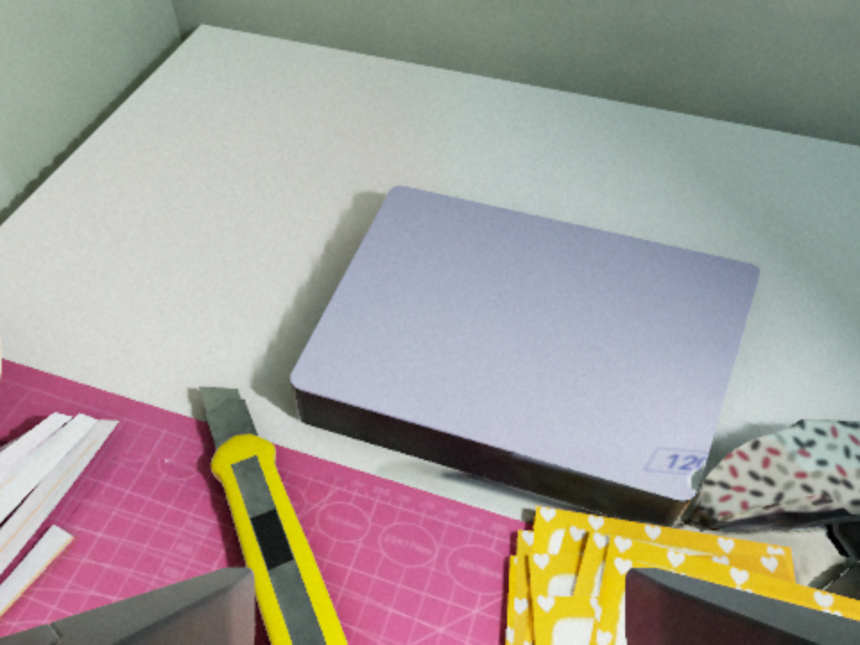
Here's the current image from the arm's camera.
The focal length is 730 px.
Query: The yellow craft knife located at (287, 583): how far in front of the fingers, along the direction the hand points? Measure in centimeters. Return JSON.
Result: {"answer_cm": 16}
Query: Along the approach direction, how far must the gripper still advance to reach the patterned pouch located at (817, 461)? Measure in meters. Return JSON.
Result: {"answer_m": 0.17}
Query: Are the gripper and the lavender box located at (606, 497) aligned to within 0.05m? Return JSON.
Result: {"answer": false}
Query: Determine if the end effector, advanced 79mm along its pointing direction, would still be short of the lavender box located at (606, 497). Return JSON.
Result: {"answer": true}
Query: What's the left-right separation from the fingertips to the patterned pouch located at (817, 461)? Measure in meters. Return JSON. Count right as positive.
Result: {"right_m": 0.15}
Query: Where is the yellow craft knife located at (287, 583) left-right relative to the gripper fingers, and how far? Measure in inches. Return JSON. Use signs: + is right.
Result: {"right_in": -2}
